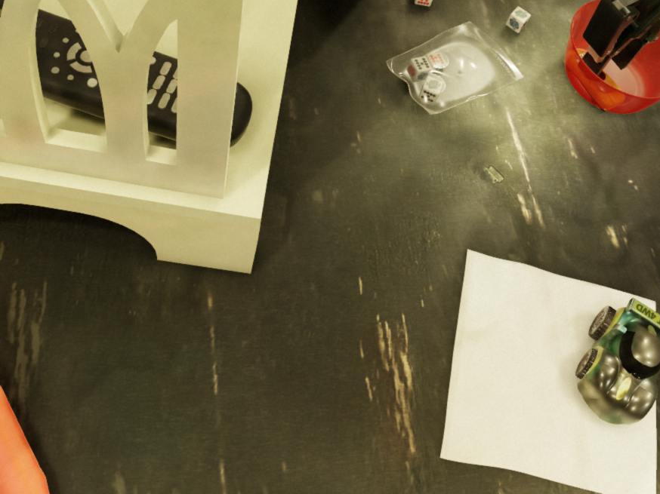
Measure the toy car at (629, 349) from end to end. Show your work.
Physical span: about 9.0 cm
Edges: (597, 415), (650, 308)
Span in the image = sqrt((650 - 597)^2 + (415 - 308)^2) = 119 px
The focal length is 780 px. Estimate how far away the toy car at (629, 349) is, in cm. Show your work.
Depth = focal length * physical span / span in the image = 780 * 9.0 / 119 = 59.0 cm
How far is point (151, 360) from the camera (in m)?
0.537
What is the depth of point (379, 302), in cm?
59.7
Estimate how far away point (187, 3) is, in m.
0.358
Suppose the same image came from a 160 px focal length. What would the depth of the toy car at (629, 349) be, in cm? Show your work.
Depth = focal length * physical span / span in the image = 160 * 9.0 / 119 = 12.1 cm
